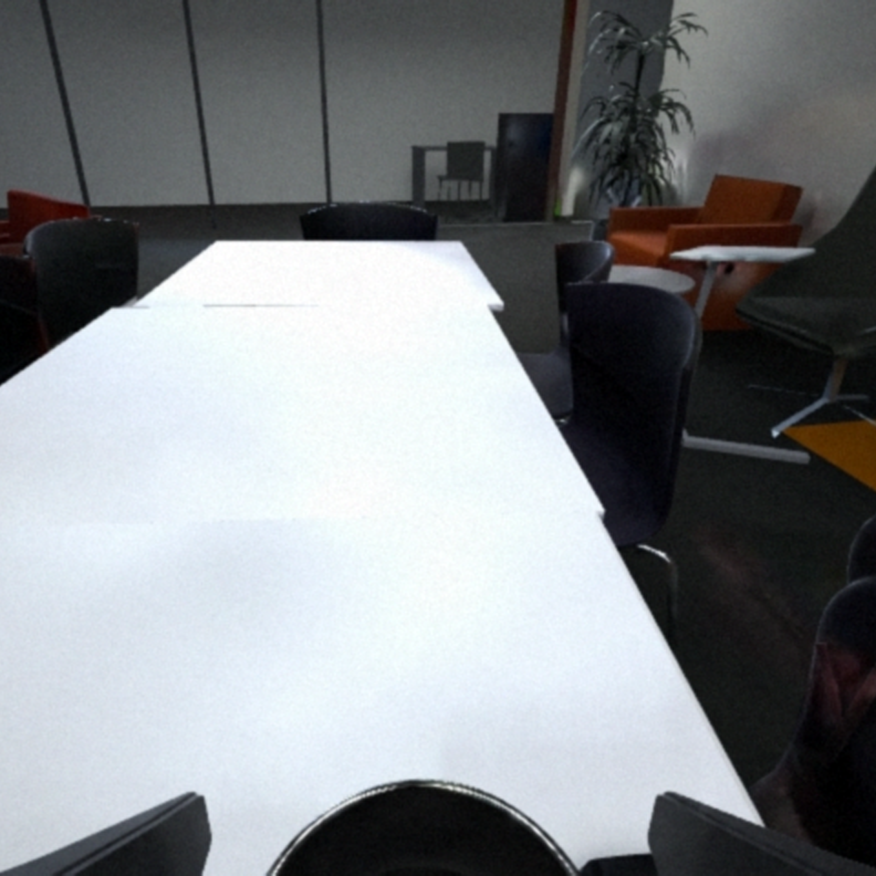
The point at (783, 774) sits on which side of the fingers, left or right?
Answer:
right
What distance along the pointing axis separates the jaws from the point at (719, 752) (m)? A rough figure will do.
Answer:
0.20 m
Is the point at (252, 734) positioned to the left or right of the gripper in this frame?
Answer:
left
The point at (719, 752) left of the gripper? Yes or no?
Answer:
no
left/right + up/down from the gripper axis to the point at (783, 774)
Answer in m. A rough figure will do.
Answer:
0.25 m right; 0.28 m down
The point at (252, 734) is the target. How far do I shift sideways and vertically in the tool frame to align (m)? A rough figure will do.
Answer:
0.10 m left; 0.22 m down
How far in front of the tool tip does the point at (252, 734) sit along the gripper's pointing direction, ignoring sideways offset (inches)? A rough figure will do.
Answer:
8 in
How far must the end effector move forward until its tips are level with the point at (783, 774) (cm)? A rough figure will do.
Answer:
23 cm
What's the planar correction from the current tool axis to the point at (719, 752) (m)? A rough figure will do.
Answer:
0.18 m right; 0.22 m down
